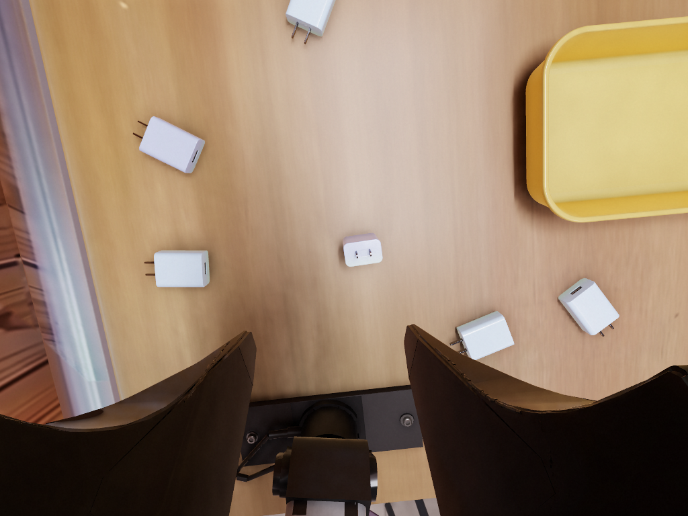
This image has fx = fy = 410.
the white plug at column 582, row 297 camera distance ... 16.8 inches
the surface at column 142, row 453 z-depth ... 2.7 inches
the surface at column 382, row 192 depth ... 16.8 inches
